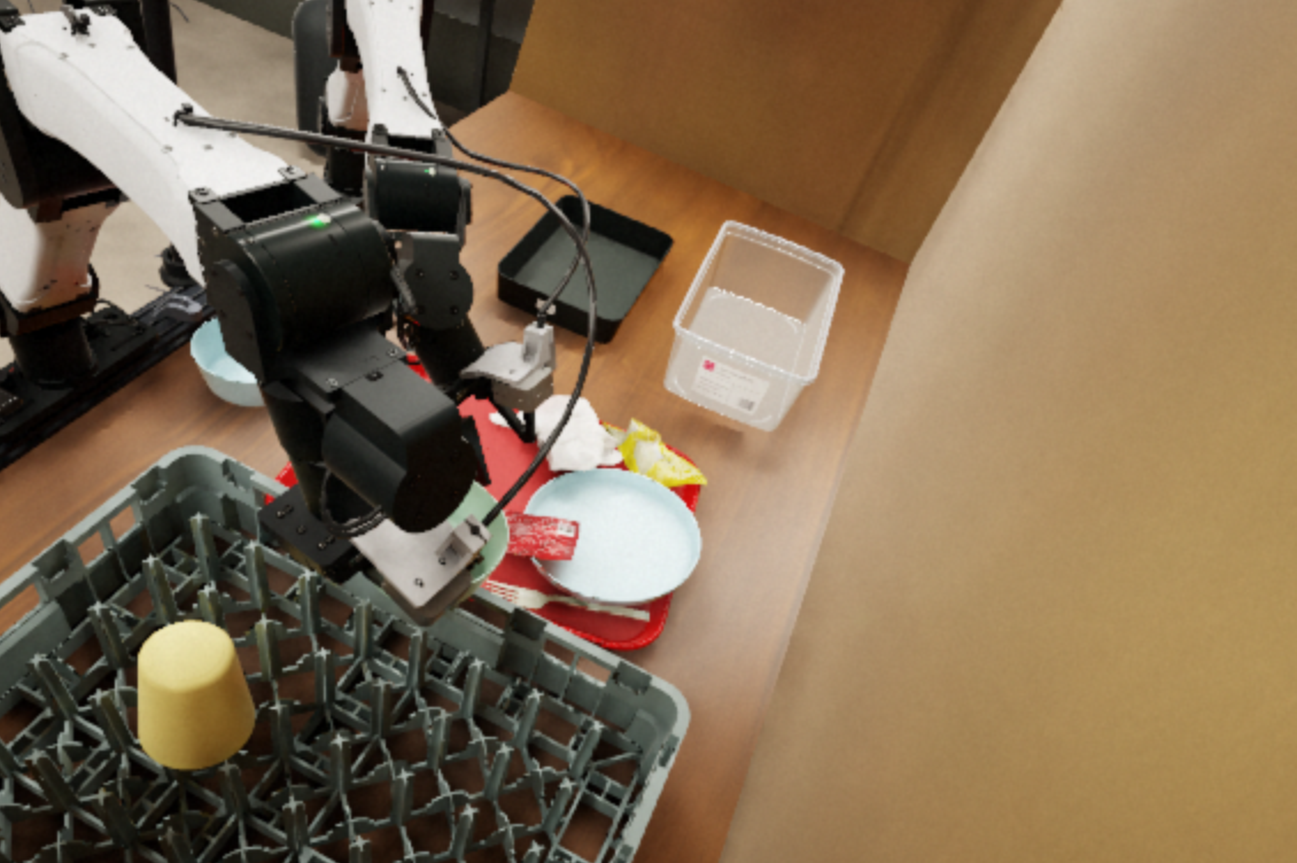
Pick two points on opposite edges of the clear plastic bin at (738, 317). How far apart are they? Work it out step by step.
Physical size ≈ 18.4 cm
Opposite edges: (684, 299), (821, 354)
Apparent size = √((821 − 684)² + (354 − 299)²) = 148 px
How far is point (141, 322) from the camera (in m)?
0.870
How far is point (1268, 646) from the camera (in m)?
0.201
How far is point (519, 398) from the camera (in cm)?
68.2
